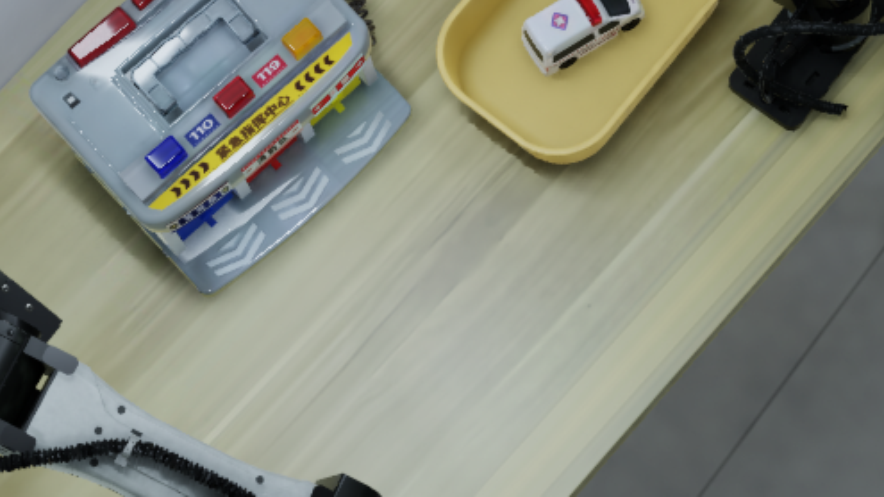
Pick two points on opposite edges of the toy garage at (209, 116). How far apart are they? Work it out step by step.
Real size ~ 23.4 cm
Edge pixels: (114, 199), (344, 1)
Apparent size = sqrt((344 - 114)**2 + (199 - 1)**2) = 303 px
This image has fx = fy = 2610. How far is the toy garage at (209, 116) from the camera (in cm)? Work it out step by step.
Distance = focal length * real size / apparent size = 2610 * 23.4 / 303 = 201.6 cm
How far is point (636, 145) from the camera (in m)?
2.109
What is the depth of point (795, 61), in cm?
211.5
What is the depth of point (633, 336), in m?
2.046
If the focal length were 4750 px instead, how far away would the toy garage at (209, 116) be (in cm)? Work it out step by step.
Distance = focal length * real size / apparent size = 4750 * 23.4 / 303 = 366.8 cm
